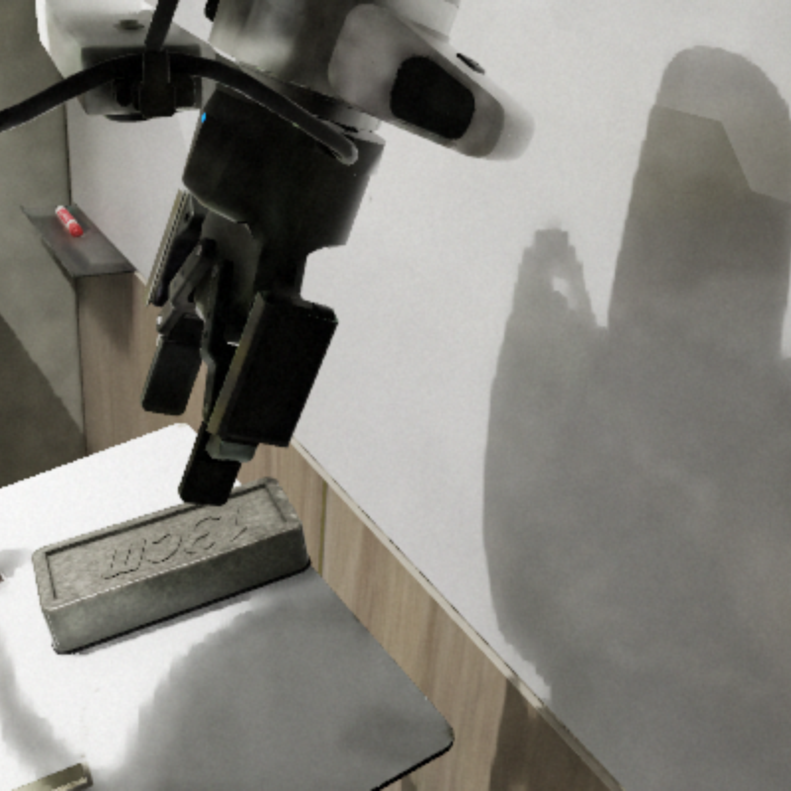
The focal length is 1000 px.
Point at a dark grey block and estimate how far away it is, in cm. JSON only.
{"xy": [244, 554], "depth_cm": 47.3}
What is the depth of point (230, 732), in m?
0.413
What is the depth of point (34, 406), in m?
1.747
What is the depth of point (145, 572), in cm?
46.2
